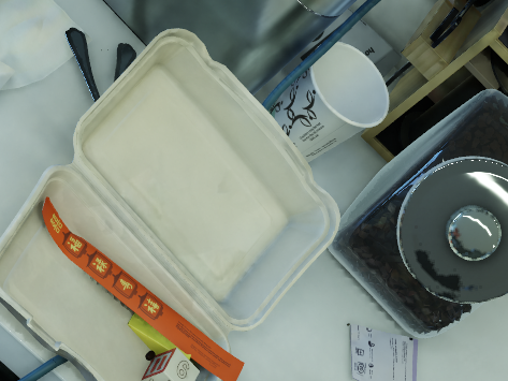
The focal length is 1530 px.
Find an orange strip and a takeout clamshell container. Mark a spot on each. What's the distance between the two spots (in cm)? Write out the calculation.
Orange strip: at (136, 301), depth ≈ 127.6 cm
Takeout clamshell container: at (223, 214), depth ≈ 136.1 cm
Offset in the image plane ≈ 11.0 cm
Depth offset = 136.1 - 127.6 = 8.5 cm
Straight-line distance = √(offset in the image plane² + depth offset²) = √(11.0² + 8.5²) = 13.9 cm
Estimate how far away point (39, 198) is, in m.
1.22
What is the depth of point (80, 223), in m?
1.26
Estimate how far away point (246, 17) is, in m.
1.36
